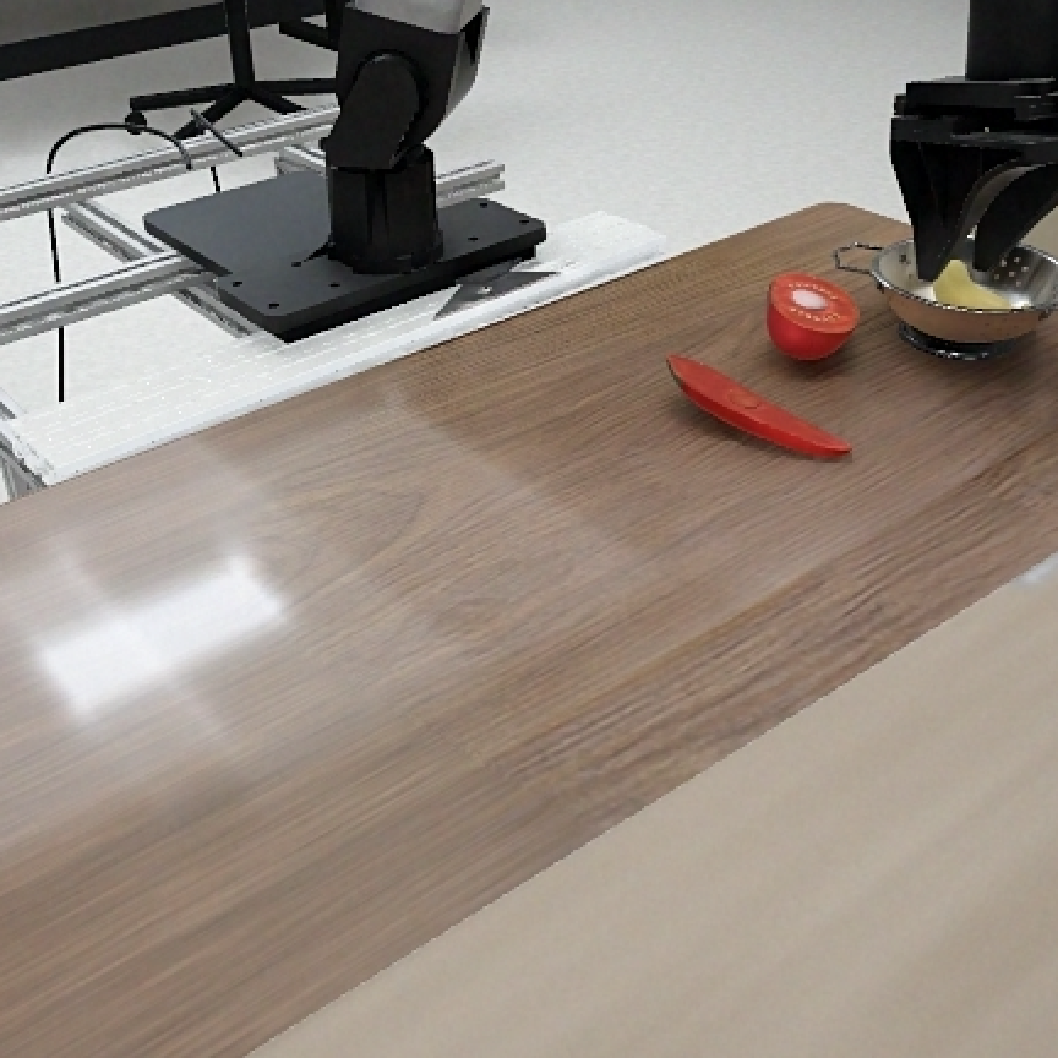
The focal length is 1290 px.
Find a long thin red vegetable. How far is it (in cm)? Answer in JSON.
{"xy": [757, 420], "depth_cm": 59.6}
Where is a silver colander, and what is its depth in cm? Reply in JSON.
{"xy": [914, 309], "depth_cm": 65.3}
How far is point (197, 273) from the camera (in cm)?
83.6
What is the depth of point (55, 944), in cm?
38.3
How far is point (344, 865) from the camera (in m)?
0.40
